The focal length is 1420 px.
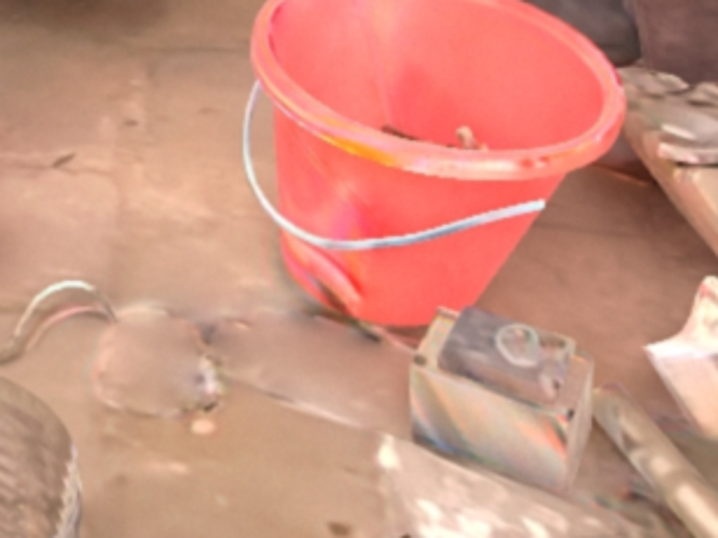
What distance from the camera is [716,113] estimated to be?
779 mm

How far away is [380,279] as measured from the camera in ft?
2.284

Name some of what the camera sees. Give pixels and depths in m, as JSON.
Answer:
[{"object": "grey electrical box", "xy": [471, 384], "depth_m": 0.638}, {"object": "red plastic bucket", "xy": [417, 52], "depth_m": 0.777}]

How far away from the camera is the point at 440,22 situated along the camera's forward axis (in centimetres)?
77.0

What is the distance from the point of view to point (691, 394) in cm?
69.1

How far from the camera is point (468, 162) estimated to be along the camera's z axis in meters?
0.622

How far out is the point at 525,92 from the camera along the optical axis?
0.760 metres

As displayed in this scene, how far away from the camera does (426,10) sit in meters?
0.768
